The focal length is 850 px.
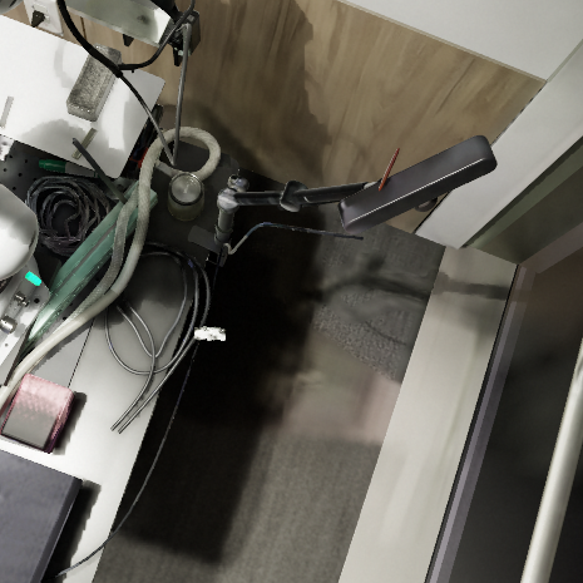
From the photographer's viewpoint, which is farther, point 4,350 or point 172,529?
point 172,529

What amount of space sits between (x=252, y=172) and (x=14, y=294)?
123.7 centimetres

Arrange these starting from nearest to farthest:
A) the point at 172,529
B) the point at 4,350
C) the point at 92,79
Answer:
1. the point at 4,350
2. the point at 92,79
3. the point at 172,529

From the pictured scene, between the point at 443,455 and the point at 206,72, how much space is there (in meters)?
1.15

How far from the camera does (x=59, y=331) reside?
1288mm

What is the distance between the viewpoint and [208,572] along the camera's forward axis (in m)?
2.09

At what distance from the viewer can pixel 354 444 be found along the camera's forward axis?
2.21m

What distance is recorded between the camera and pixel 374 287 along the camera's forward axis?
2.32 metres

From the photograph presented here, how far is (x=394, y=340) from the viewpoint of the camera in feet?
7.52

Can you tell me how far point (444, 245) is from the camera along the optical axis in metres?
2.37

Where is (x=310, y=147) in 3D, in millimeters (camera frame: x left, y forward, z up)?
(-46, 2082, 356)

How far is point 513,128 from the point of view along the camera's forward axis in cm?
168.8

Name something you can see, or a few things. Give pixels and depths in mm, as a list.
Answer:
- metal cup (189, 184): 1351 mm
- grey rectangular block (88, 88): 1356 mm
- grey cable coil (64, 250): 1338 mm
- pink box (30, 423): 1218 mm

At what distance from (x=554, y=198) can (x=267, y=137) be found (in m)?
0.71

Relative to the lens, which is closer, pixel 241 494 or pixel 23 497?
pixel 23 497

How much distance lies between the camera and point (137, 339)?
53.02 inches

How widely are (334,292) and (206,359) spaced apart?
38.9cm

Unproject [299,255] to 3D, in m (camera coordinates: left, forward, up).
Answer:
(-0.021, 2.313, 0.099)
